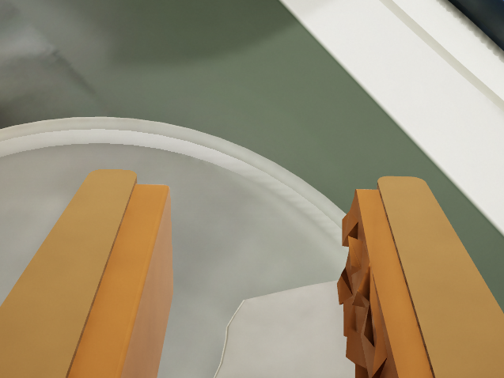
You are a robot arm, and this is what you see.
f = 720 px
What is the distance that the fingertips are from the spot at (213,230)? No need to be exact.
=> ~0.10 m
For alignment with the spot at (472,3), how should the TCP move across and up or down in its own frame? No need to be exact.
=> Right by 0.07 m, down by 0.02 m
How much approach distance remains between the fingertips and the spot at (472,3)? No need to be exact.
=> ~0.18 m
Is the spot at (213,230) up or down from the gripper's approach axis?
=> Down
